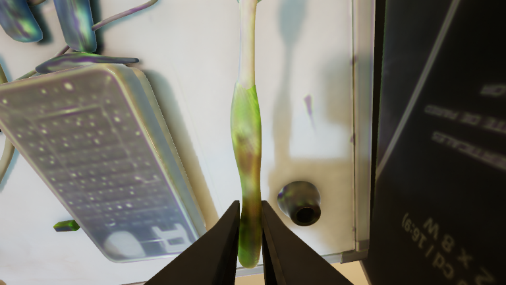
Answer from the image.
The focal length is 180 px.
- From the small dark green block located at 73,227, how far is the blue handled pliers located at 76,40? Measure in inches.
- 6.6 inches
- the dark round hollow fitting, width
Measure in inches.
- 1.5 inches
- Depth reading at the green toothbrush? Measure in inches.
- 3.6 inches
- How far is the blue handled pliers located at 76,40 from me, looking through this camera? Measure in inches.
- 4.4 inches
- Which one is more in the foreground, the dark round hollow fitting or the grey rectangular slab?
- The grey rectangular slab
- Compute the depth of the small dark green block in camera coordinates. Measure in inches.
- 6.8 inches
